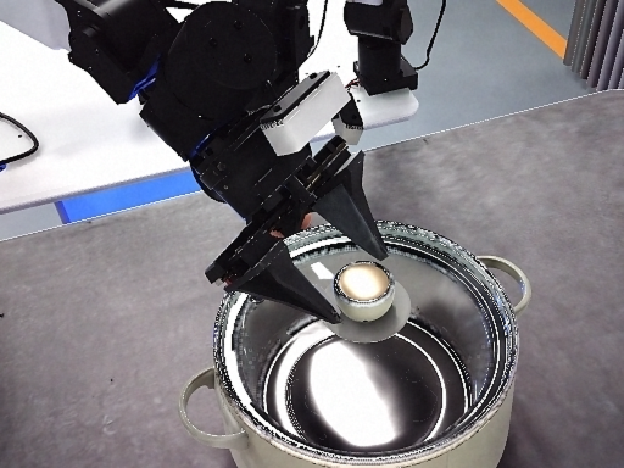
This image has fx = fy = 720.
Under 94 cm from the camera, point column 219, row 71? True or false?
true
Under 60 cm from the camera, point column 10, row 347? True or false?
false
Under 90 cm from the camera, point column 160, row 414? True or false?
true
